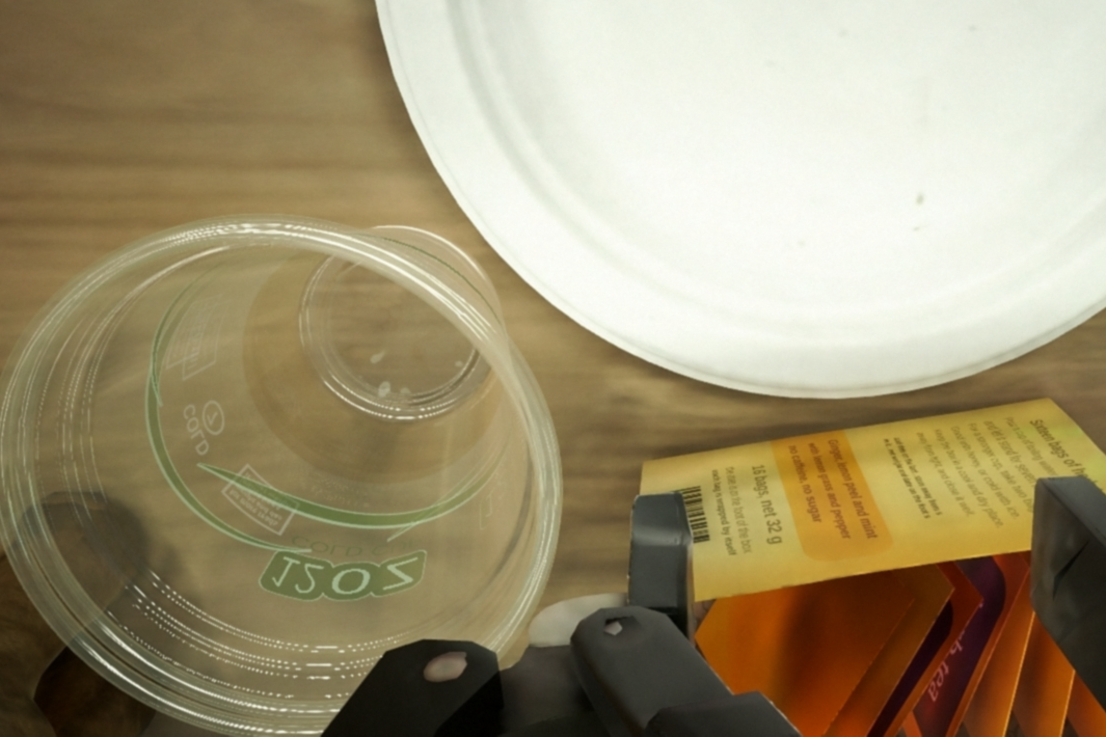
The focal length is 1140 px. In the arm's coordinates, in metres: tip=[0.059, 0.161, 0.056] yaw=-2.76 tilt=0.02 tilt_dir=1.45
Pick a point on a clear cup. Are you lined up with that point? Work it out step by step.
Clear cup: pixel (231, 536)
Spot straight below the gripper: (763, 315)
Offset right in the picture: about -0.119 m
Offset up in the picture: about -0.026 m
Picture right, in the arm's axes = (cos(yaw), sin(yaw)) = (cos(-2.76), sin(-2.76)) = (-0.928, -0.372)
Picture up, in the arm's axes = (-sin(yaw), cos(yaw)) = (0.372, -0.928)
Move = offset right * picture right + offset up * picture up = -0.119 * (-0.928, -0.372) + (-0.026) * (0.372, -0.928) = (0.101, 0.068) m
Goal = tip + move = (0.059, 0.161) + (0.101, 0.068) = (0.160, 0.229) m
Distance to move = sqrt(0.101^2 + 0.068^2) = 0.122 m
Lined up (within 0.02 m)? 0.122 >= 0.02, so no
